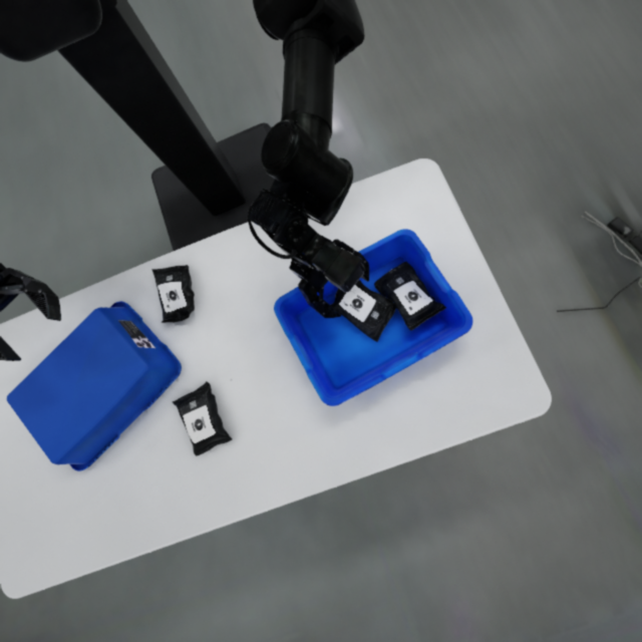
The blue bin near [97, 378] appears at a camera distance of 0.70 meters.
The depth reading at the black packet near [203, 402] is 0.72 meters.
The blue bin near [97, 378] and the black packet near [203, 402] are 0.22 meters apart.
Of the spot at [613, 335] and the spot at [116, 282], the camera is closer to the spot at [116, 282].
